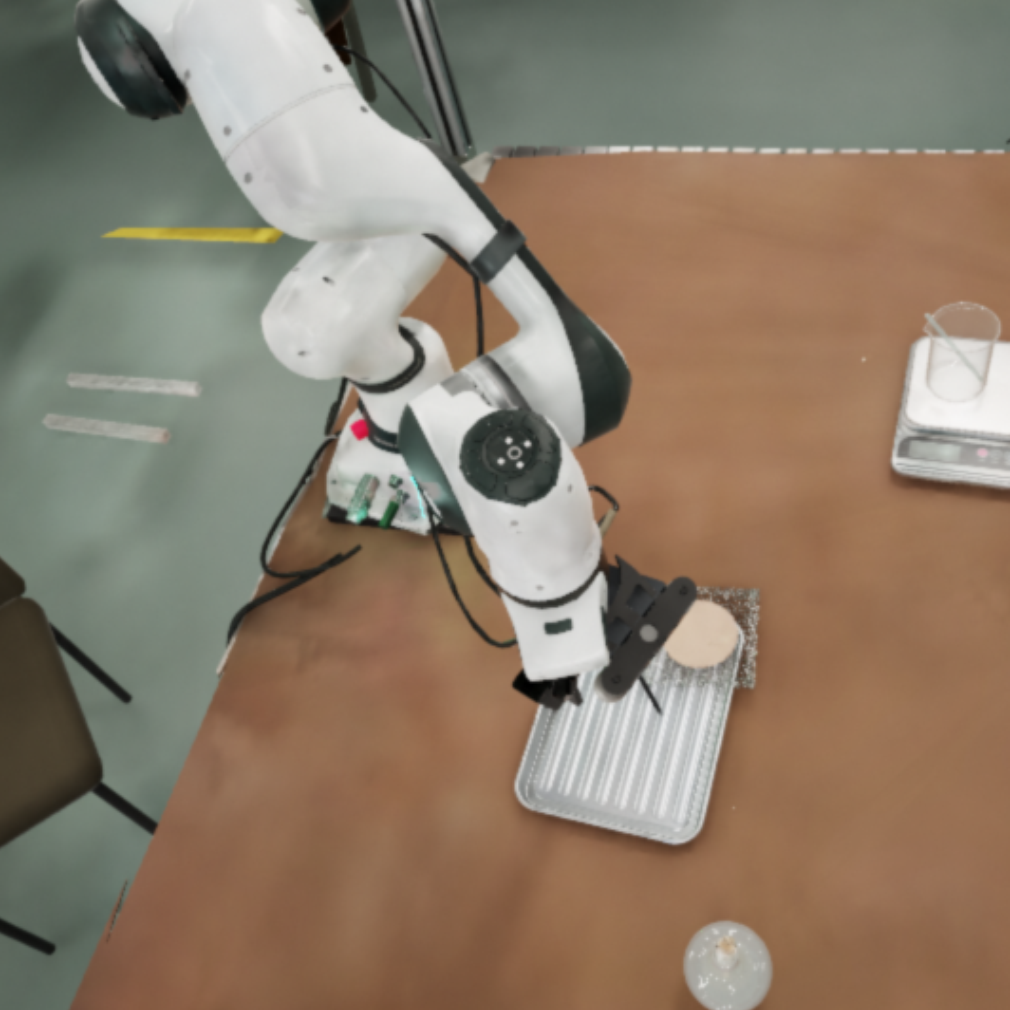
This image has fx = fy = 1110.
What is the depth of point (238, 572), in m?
2.340
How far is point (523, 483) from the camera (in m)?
0.721
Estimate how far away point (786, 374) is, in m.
1.416
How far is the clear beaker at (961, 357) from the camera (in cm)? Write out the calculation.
Real size ~ 11.5 cm
Opposite edges: (961, 301), (961, 402)
Size in pixels = 402 - 301 = 101 px
Distance = focal length * real size / size in pixels = 1110 * 11.5 / 101 = 126.4 cm
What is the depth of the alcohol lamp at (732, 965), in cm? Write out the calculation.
Real size ~ 7.6 cm
Opposite edges: (689, 987), (766, 949)
Size in pixels = sqrt((766 - 689)**2 + (987 - 949)**2) = 86 px
Distance = focal length * real size / size in pixels = 1110 * 7.6 / 86 = 98.1 cm
